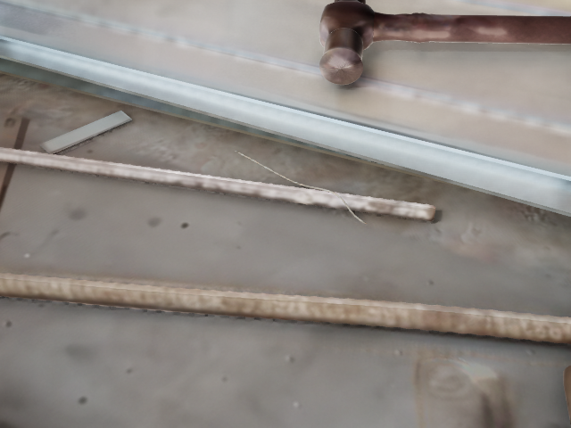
Find the distance between the ball peen hammer at (343, 26) and the camera. (in inches)
21.9 in
Straight-line distance, the small grey metal strip at (62, 145) to the long thin brown rod at (354, 313)? (in inches)
13.6 in
The long thin brown rod at (354, 313) — depth? (in inches)
18.9 in
Work out whether the surface at (506, 65) or the small grey metal strip at (62, 145) is the more distant one.
the small grey metal strip at (62, 145)
Compute the depth of the surface at (433, 400) in camera coordinates. (in inches)
17.6 in
Straight-line distance, the surface at (298, 264) to the ball peen hammer at (343, 26)? (in inches)
7.8 in
Please report the distance between the lens and the surface at (207, 5). (in inches)
26.2 in
